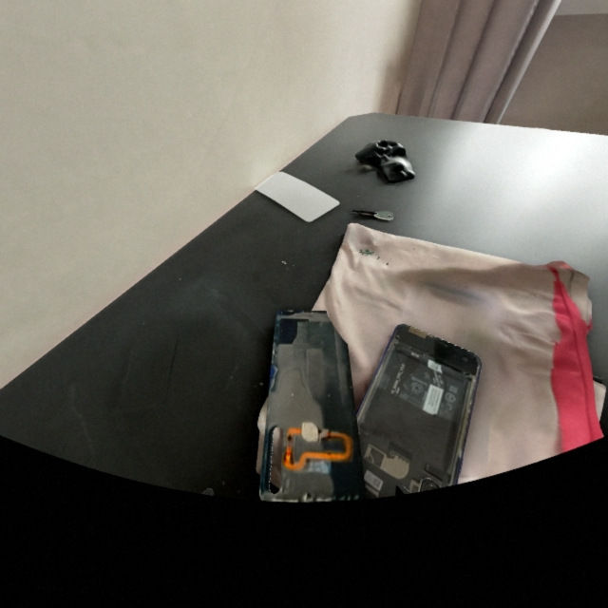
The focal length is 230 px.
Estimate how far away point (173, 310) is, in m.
0.271
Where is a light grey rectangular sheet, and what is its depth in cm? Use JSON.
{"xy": [309, 203], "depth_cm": 37.6}
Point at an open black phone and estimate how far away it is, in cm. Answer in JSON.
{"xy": [428, 412], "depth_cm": 17.9}
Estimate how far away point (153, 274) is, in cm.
30.8
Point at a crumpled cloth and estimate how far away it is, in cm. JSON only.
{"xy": [381, 157], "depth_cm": 42.5}
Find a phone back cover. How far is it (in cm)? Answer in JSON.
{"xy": [309, 452], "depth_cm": 16.6}
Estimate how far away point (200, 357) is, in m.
0.233
